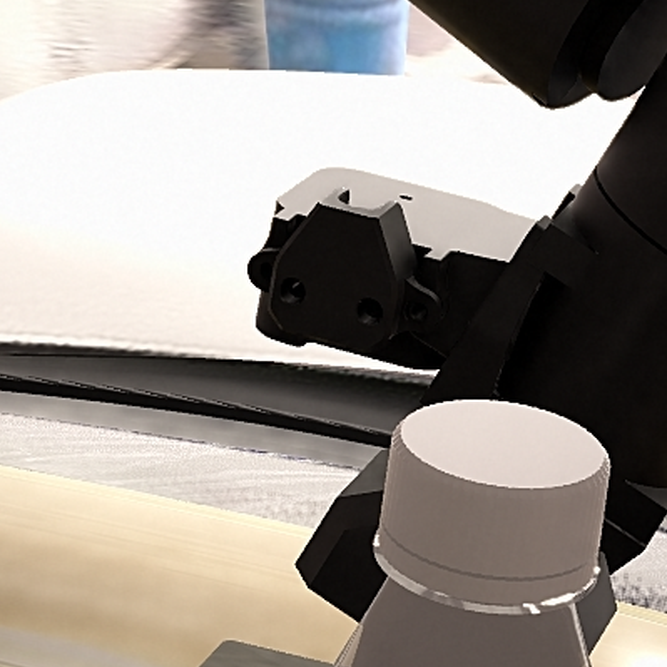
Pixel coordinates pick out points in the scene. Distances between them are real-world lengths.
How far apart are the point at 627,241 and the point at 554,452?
0.240m

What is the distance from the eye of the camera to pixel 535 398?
665 millimetres

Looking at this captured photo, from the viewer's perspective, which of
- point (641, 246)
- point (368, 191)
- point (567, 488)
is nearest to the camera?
point (567, 488)

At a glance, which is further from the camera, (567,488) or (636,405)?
(636,405)

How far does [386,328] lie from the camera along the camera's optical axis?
25.78 inches

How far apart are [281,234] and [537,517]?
271mm

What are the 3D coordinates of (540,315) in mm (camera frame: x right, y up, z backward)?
(46, 4, -666)

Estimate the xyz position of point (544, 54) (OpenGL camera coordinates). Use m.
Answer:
(0.047, 0.062, -0.660)

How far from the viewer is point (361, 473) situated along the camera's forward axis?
633 mm

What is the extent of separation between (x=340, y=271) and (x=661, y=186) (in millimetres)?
72

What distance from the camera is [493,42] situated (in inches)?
26.40

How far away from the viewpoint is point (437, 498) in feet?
1.332

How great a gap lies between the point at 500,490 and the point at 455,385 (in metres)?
0.265

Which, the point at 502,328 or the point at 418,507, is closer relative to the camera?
the point at 418,507

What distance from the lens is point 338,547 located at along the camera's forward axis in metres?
0.616

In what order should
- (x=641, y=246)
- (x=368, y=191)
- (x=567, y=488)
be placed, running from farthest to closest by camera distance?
(x=368, y=191)
(x=641, y=246)
(x=567, y=488)

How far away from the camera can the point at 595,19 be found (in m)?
0.660

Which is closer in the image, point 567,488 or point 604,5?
point 567,488

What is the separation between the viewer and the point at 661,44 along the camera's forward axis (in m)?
0.680

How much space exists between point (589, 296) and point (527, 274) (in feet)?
0.049

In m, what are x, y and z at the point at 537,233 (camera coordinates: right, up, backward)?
(0.045, 0.022, -0.659)

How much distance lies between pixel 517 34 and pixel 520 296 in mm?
58

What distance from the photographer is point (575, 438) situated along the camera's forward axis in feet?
1.379
